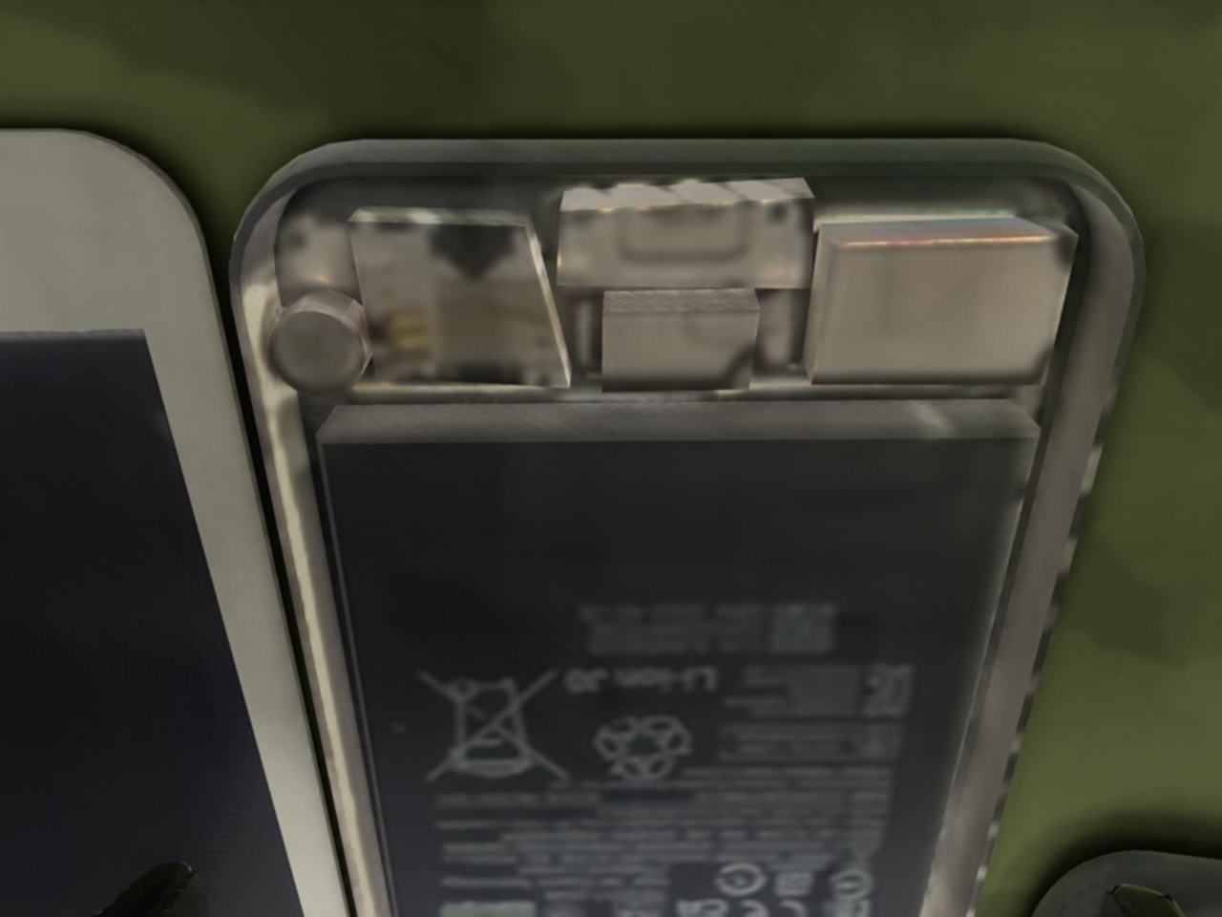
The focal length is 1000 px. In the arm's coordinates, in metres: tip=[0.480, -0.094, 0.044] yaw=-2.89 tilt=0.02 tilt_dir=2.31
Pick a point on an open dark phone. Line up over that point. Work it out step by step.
Open dark phone: pixel (742, 376)
Going straight down, the gripper lands at: (645, 807)
Offset right in the picture ≈ 0.006 m
Offset up in the picture ≈ 0.049 m
Picture right, in the arm's axes = (cos(yaw), sin(yaw)) = (cos(-2.89), sin(-2.89)) = (-0.969, -0.249)
Picture up, in the arm's axes = (-sin(yaw), cos(yaw)) = (0.249, -0.969)
Move = offset right × picture right + offset up × picture up = 0.006 × (-0.969, -0.249) + 0.049 × (0.249, -0.969) = (0.006, -0.049) m
Goal = tip + move = (0.480, -0.094) + (0.006, -0.049) = (0.486, -0.143) m
Length of the move = √(0.006² + (-0.049)²) = 0.049 m
Already lined up (within 0.02 m)? 0.049 ≥ 0.02, so no
